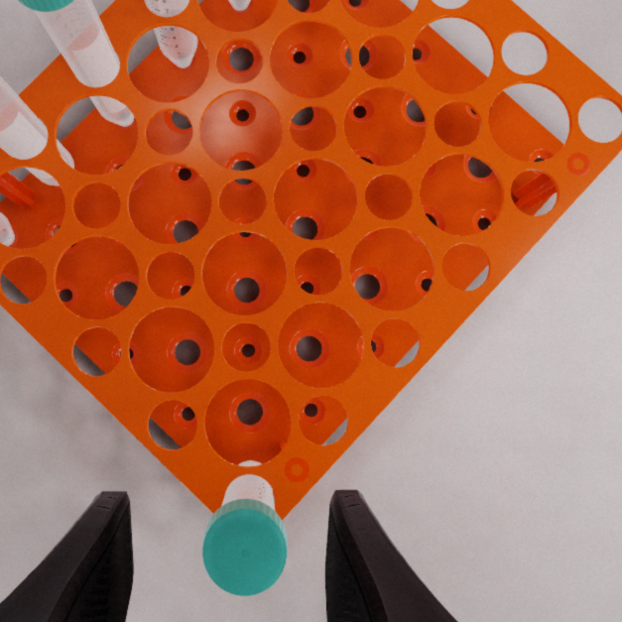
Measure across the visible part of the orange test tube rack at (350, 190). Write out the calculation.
Real size ≈ 17.0 cm
Opposite edges: (101, 13), (451, 335)
Size in pixels = √((451 - 101)² + (335 - 13)²) = 476 px
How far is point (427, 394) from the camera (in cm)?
27.1
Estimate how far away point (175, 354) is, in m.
0.27
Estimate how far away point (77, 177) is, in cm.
22.2
